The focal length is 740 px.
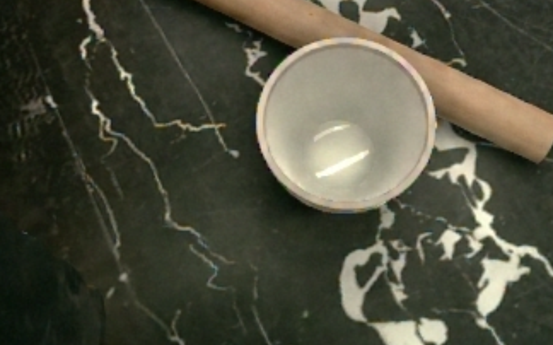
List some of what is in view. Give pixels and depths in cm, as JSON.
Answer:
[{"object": "small white crucible", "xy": [369, 134], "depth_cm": 22.1}]

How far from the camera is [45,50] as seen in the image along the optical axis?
233 mm

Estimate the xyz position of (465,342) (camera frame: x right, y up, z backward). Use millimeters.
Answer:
(53, -48, -210)

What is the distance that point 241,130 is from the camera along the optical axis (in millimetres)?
226

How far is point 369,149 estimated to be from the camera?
0.723 ft

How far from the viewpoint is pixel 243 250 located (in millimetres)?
218

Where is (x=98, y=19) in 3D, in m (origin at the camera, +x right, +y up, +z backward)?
(-0.057, 0.049, -0.235)

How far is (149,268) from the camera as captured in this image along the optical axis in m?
0.217

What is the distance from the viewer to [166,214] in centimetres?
22.1

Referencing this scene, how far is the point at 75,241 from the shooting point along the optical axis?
0.220m

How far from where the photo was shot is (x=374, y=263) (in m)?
0.216
